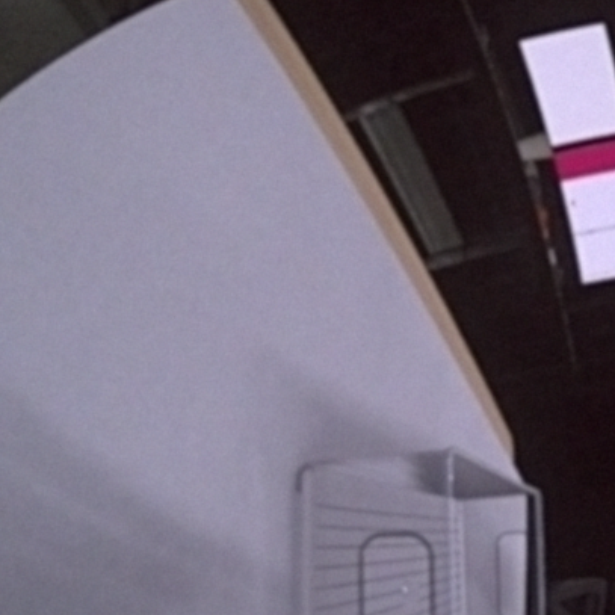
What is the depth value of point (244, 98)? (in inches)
Approximately 9.6 inches.
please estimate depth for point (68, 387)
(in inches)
Approximately 5.1 inches.
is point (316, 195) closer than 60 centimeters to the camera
Yes.
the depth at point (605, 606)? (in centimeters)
Approximately 34.0 centimeters.
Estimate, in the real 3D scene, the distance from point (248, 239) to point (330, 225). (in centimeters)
Approximately 8.7 centimeters.
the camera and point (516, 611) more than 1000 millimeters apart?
No.
